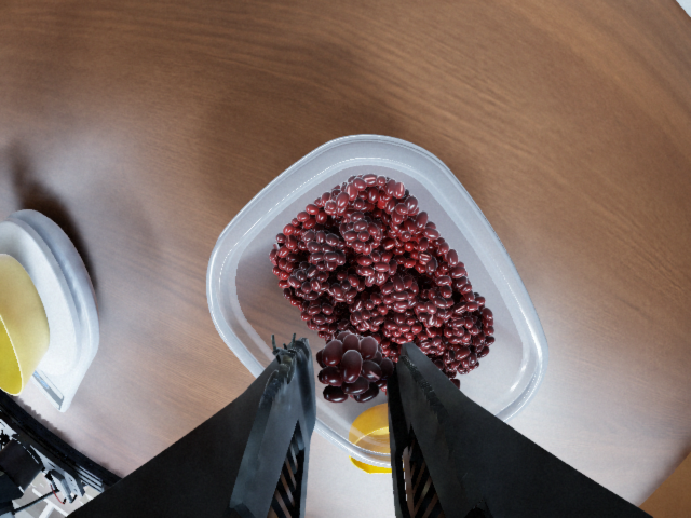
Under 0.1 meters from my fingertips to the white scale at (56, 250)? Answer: No.
